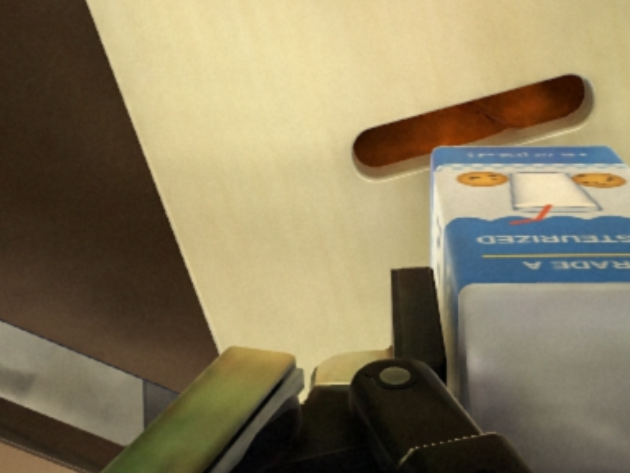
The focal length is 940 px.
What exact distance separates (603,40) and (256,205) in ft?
0.29

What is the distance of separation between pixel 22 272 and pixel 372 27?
20.1 cm

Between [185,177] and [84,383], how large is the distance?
40.30 inches

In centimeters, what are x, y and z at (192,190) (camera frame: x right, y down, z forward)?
(-2.9, -1.1, 22.7)

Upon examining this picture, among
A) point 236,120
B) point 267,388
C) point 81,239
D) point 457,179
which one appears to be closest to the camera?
point 267,388

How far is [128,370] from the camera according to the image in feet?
1.23

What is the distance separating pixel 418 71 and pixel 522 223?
0.234 feet

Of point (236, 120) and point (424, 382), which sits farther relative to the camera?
point (236, 120)

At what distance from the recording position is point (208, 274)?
0.23 m

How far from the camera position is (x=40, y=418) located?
24.9 cm

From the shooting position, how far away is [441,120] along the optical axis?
247mm

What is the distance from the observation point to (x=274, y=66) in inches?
8.50

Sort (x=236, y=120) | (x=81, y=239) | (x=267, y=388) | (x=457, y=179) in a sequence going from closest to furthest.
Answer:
(x=267, y=388)
(x=457, y=179)
(x=236, y=120)
(x=81, y=239)

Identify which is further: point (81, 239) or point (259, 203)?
point (81, 239)

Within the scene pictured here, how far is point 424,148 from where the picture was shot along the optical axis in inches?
9.76

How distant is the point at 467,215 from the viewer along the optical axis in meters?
0.16

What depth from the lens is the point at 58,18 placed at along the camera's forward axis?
1.061ft

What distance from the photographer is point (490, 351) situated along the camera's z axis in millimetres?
126

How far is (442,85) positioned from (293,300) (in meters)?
0.07

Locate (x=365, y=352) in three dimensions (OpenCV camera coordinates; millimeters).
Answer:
(8, 17, 139)

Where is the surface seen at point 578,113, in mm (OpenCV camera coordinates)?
(64, -30, 225)
